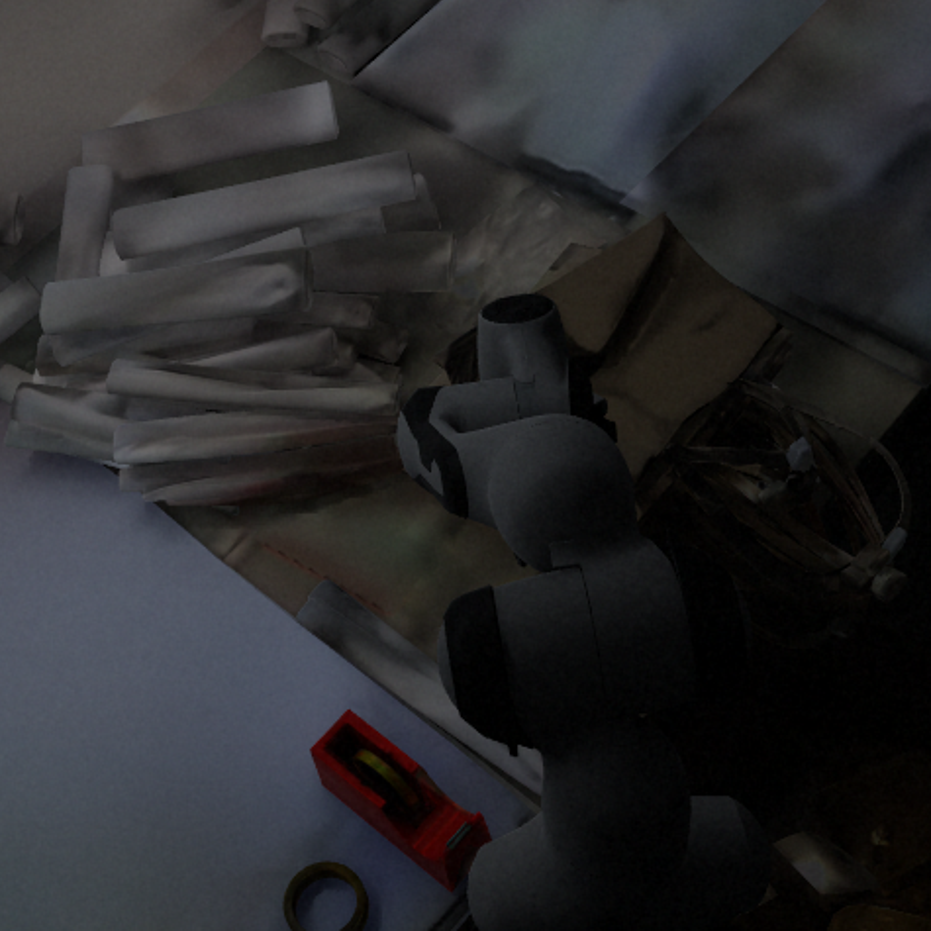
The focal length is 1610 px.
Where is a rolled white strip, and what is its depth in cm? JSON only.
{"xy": [300, 193], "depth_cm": 211.6}
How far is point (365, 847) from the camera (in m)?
1.780
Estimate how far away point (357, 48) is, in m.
2.469
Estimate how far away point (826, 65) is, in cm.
227.7
